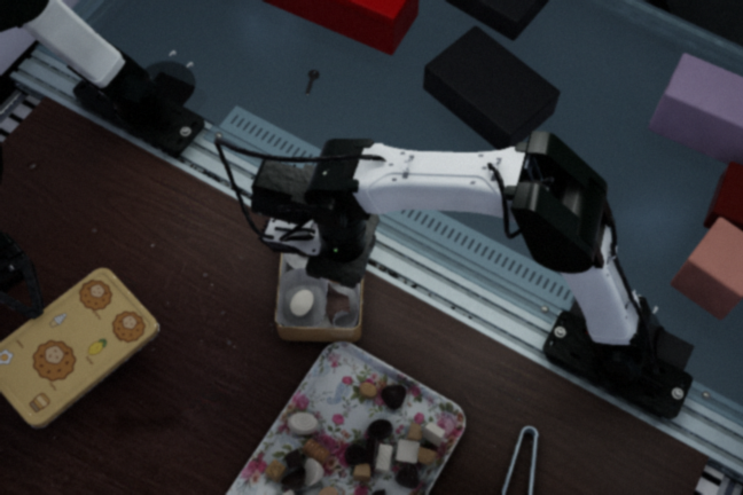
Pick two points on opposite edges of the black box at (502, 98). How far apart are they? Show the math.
Actual size ≈ 18.9 cm
Opposite edges: (443, 50), (537, 127)
Apparent size = √((537 − 443)² + (127 − 50)²) = 122 px
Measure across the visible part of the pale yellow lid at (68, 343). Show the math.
Actual size ≈ 11.6 cm
Opposite edges: (43, 313), (100, 382)
Apparent size = √((100 − 43)² + (382 − 313)²) = 89 px
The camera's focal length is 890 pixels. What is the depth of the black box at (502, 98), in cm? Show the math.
Depth = focal length × actual size ÷ apparent size = 890 × 18.9 ÷ 122 = 137.9 cm
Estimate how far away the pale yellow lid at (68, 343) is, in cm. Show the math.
Depth = focal length × actual size ÷ apparent size = 890 × 11.6 ÷ 89 = 116.0 cm
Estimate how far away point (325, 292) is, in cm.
124.7
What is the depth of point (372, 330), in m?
1.24
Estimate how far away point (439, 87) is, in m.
1.38
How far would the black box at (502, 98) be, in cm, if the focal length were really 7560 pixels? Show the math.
Depth = focal length × actual size ÷ apparent size = 7560 × 18.9 ÷ 122 = 1171.2 cm
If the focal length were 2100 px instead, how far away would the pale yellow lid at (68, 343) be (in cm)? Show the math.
Depth = focal length × actual size ÷ apparent size = 2100 × 11.6 ÷ 89 = 273.7 cm
